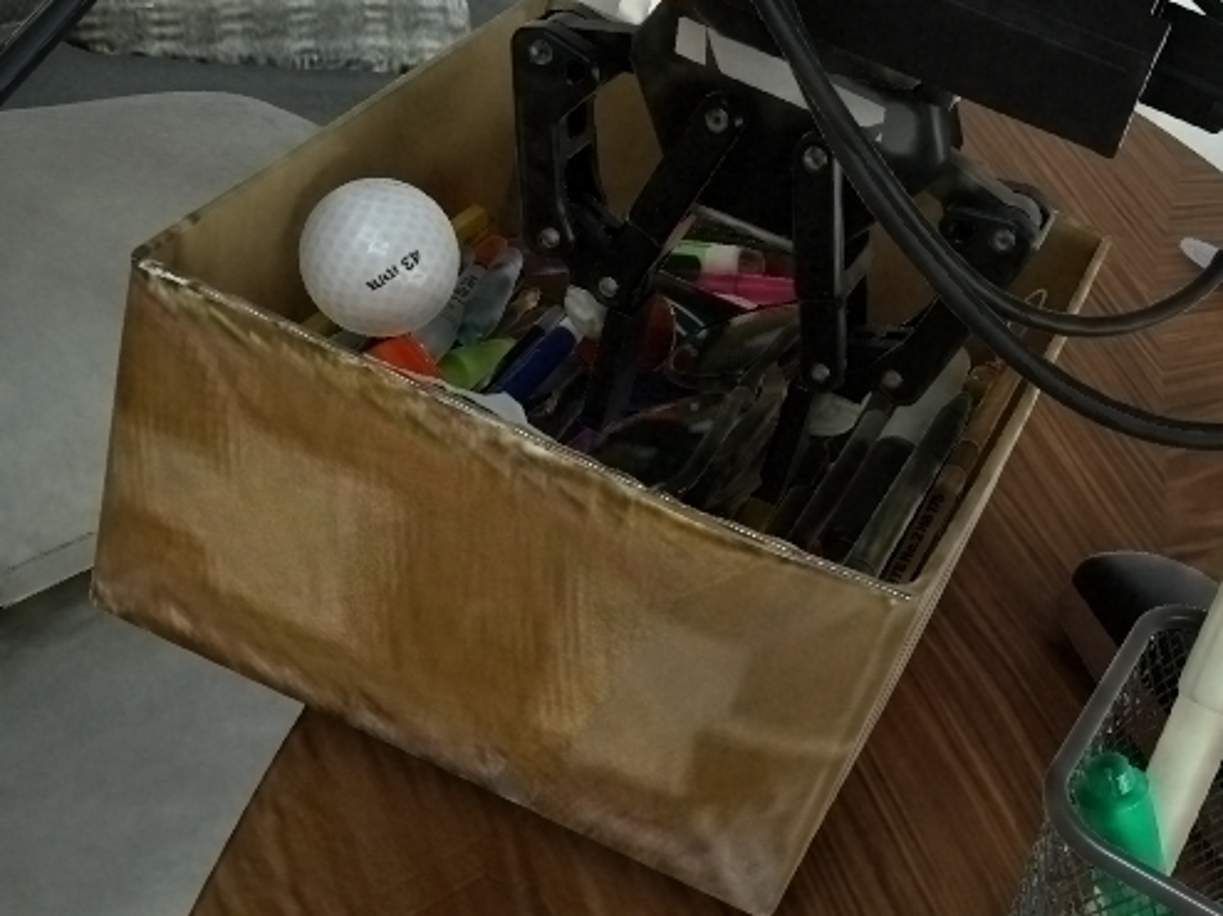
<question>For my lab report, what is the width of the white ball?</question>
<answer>approximately 0.04 meters</answer>
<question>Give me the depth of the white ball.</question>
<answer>approximately 0.49 meters</answer>
